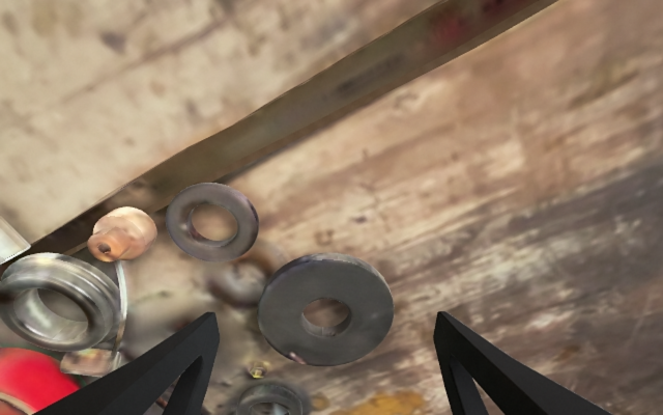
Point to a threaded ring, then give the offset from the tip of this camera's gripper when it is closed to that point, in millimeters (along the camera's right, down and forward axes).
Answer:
[101, 304], offset (-84, -8, -3)

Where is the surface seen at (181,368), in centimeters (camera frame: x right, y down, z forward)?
(-4.4, 4.7, 8.7)

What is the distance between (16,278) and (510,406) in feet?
0.511

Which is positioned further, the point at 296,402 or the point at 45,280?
the point at 296,402

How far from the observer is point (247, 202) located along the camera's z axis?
0.100 metres

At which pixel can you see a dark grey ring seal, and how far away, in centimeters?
(256, 394), 13.6 centimeters

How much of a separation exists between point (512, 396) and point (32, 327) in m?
0.163

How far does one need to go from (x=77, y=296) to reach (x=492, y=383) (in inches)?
5.34

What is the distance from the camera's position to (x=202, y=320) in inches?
4.00

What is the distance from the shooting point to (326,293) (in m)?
0.113

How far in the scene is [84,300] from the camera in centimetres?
10.7

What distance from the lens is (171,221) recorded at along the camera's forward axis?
101 mm

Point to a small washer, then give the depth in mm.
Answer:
(240, 203), 99 mm

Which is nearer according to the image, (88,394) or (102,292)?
(88,394)

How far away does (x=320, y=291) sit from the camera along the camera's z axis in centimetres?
11.2

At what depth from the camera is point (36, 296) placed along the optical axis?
0.118 meters

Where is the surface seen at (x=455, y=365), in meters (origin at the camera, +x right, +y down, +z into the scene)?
(0.042, 0.053, 0.100)

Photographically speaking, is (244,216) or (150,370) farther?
(244,216)

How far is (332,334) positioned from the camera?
4.84 inches

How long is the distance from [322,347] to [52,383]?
0.383 feet

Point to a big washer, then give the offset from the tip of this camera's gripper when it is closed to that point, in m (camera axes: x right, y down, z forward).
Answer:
(288, 285), offset (-0.014, -0.015, -0.002)
